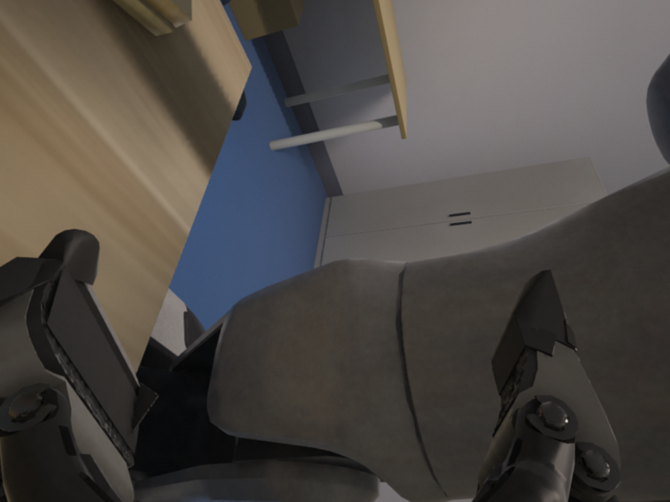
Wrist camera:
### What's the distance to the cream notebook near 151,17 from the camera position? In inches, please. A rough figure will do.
14 inches.

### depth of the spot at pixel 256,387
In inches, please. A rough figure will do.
14 inches.

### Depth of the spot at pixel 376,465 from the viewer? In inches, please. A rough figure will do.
13 inches.

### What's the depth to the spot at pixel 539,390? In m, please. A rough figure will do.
0.09 metres.

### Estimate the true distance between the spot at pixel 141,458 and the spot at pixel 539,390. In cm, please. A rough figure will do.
73 centimetres.

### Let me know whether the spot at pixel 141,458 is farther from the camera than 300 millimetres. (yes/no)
Yes.

